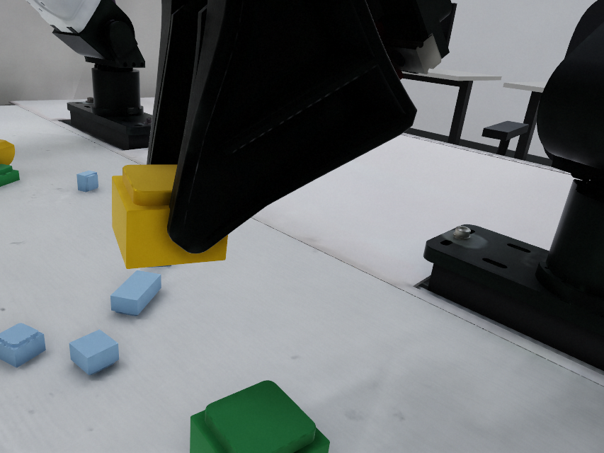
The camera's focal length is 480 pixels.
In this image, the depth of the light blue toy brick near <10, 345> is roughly 21.4 cm.
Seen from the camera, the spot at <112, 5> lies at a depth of 58.4 cm.
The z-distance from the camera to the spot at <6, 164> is 45.1 cm.
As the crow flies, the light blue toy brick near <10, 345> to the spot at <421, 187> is 45.2 cm.
